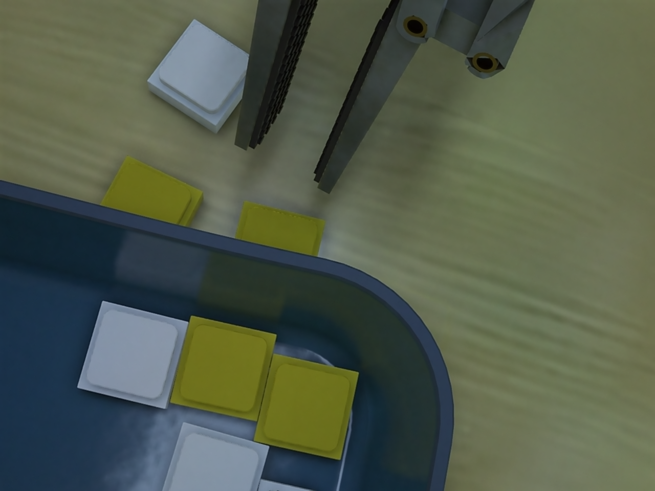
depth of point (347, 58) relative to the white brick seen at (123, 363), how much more by 0.051 m
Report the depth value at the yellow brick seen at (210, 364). Its depth is about 0.309 m.
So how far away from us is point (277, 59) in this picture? The depth is 0.244 m.
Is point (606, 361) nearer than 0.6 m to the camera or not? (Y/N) Y
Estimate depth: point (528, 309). I'd estimate 0.344 m.
